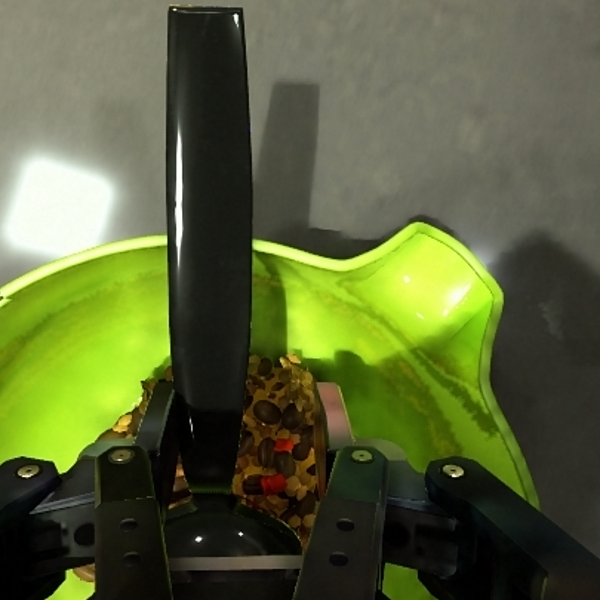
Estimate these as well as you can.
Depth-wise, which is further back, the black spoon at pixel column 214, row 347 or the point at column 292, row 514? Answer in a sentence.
The point at column 292, row 514 is more distant.
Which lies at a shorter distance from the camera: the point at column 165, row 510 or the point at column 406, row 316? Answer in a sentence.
The point at column 165, row 510 is closer to the camera.
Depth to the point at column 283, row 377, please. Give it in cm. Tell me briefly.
About 25.2 centimeters.
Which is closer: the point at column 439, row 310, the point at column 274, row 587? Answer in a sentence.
It's the point at column 274, row 587.
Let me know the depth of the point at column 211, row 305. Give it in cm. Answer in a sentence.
That's 17.7 centimeters.
